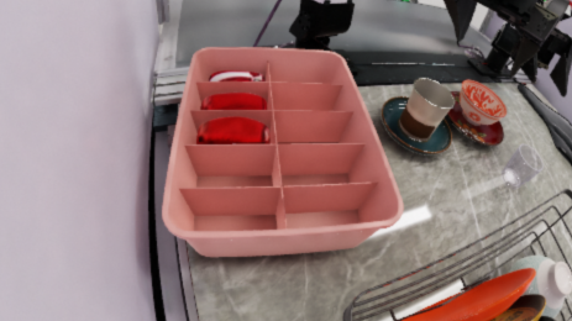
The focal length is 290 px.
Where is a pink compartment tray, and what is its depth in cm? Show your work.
Location: (237, 198)
Edge pixels: (170, 151), (383, 151)
Size in the image = 383 - 170 = 213 px
Actual size: about 24.1 cm
Distance from the camera = focal length * actual size / size in the image = 290 * 24.1 / 213 = 32.8 cm
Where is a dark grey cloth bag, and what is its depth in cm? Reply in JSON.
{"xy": [557, 130], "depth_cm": 57.5}
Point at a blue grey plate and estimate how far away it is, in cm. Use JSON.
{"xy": [416, 146], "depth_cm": 45.8}
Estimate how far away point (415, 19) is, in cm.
90.2
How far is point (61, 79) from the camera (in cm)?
14.7
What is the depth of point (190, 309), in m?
0.27
